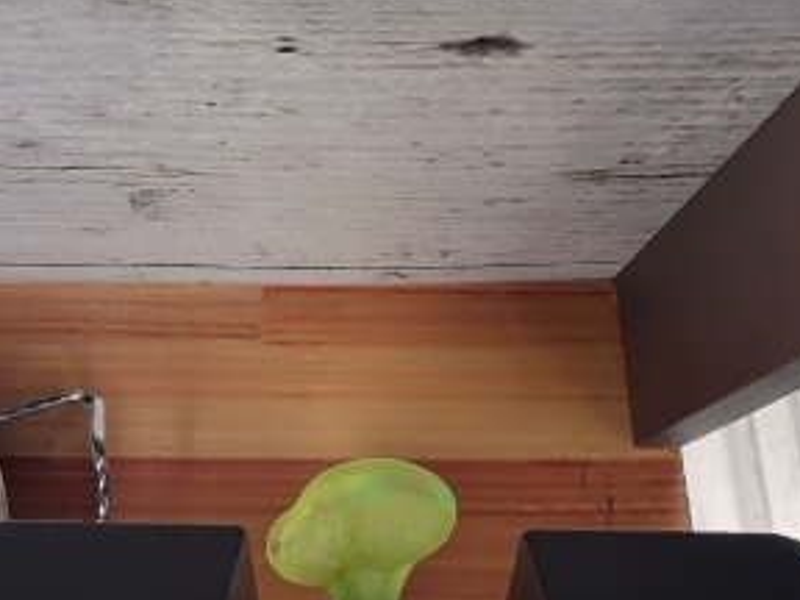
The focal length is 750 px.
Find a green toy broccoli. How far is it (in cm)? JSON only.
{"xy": [365, 576], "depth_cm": 14.1}
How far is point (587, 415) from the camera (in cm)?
19.7
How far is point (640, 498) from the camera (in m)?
0.190
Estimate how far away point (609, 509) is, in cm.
18.9
